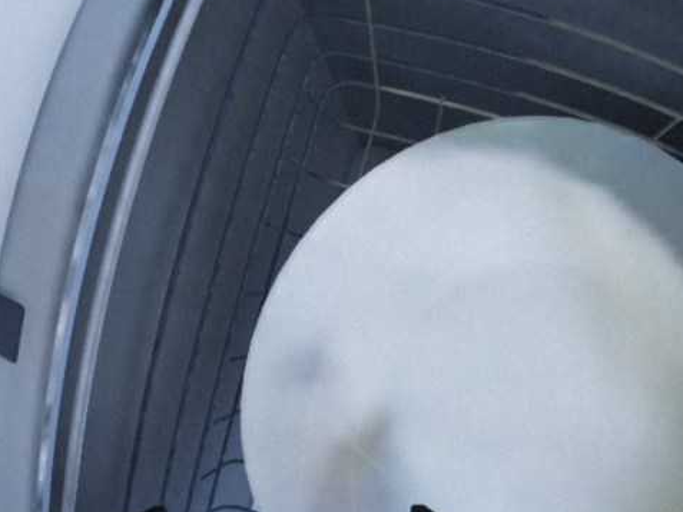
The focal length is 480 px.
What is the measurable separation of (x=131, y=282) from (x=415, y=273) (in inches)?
3.88

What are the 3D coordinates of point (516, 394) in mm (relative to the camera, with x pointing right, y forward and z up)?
(65, 162, -50)

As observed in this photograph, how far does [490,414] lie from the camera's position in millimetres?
163

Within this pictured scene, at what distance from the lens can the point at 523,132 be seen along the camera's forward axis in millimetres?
141

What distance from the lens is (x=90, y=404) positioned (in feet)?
0.299

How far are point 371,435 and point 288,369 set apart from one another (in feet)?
0.137

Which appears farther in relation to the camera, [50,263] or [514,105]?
[514,105]

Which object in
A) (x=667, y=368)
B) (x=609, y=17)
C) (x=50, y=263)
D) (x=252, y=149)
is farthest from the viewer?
(x=667, y=368)

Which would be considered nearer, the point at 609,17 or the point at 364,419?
the point at 609,17

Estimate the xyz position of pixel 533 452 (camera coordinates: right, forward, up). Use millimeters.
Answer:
(73, 159, -73)

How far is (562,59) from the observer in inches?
4.95

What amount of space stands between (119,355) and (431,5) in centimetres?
12.4

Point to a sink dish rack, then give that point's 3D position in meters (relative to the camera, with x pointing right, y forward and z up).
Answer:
(65, 160), at (-0.050, 0.075, 0.018)

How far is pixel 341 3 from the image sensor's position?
0.135 metres

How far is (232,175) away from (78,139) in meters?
0.061

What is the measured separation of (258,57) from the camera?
12.7cm

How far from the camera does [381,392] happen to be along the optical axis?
0.551 feet

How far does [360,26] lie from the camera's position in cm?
14.7
